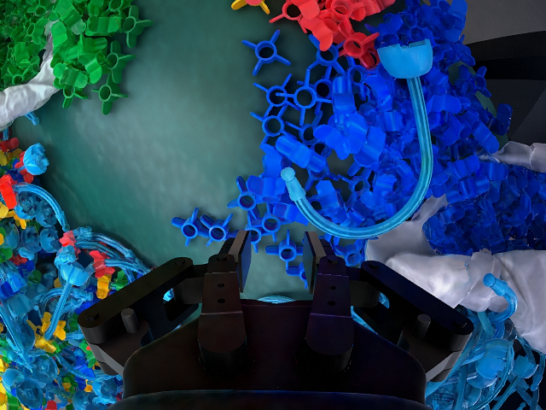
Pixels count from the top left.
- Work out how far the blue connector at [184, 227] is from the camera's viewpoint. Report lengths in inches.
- 12.1 in.
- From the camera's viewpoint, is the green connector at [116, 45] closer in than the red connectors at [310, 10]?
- no
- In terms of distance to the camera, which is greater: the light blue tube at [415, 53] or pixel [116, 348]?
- The farther one is the light blue tube at [415, 53].
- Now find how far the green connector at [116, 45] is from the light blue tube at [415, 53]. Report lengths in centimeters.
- I get 31.6 cm.
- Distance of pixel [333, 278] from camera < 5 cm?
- no
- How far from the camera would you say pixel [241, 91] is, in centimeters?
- Its depth is about 25.7 cm.
